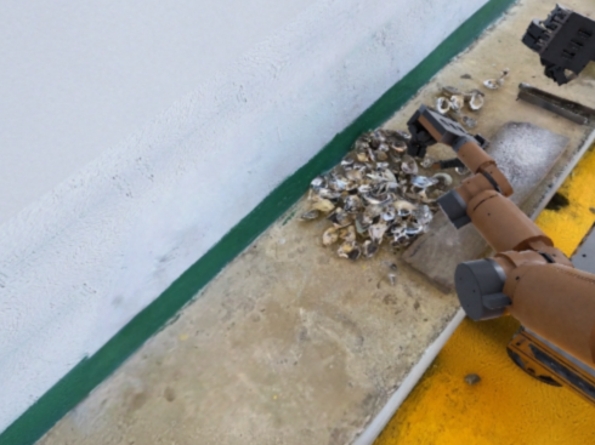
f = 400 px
(1) Tell me how far it is between the spot at pixel [566, 306] and the shell seen at [381, 197]. (in mm)
Solution: 587 millimeters
(2) What's the range from the camera to the brown metal rod seen at [526, 87] in mm?
Solution: 1273 millimeters
(3) What's the length of the vector from the bar seen at [539, 101] to the brown metal rod seen at [526, 87] in mm?
Solution: 78 millimeters
(4) please estimate depth for the spot at pixel [347, 159]
(in mm)
Solution: 1209 millimeters
(5) Checking: how far is the spot at pixel [508, 133] from my camera right now in mm?
Solution: 1175 millimeters
(6) How far apart are the spot at pixel [559, 55] and the spot at pixel [508, 133] in real space, point to point in mm?
Solution: 241 millimeters
(7) Looking at this photo, is the shell seen at [381, 197] or the bar seen at [539, 101] farther from where the picture was taken?
Solution: the bar
(8) Could you estimate how far the spot at pixel [425, 210] is from the camera in mm?
Solution: 1010 millimeters
